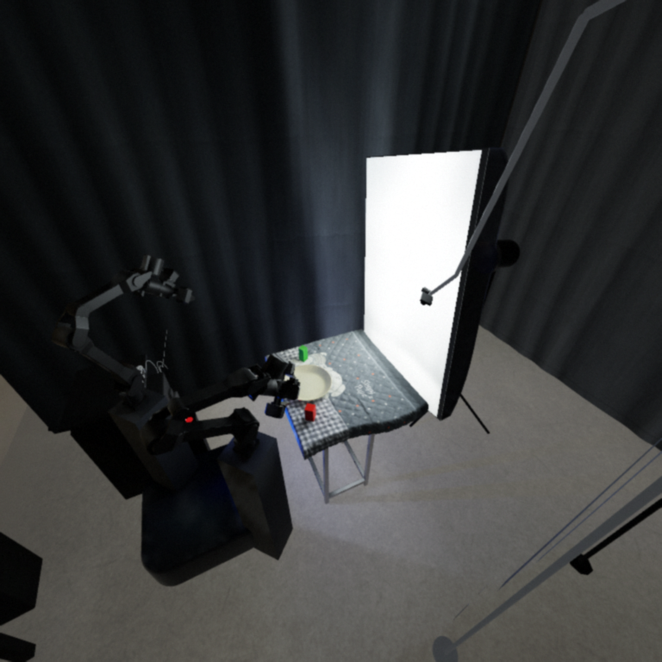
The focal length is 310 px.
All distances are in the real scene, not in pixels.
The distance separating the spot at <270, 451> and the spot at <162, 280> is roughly 0.73 m.
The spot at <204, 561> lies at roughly 1.26 m from the camera.
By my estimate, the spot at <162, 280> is 1.13 m from the camera.
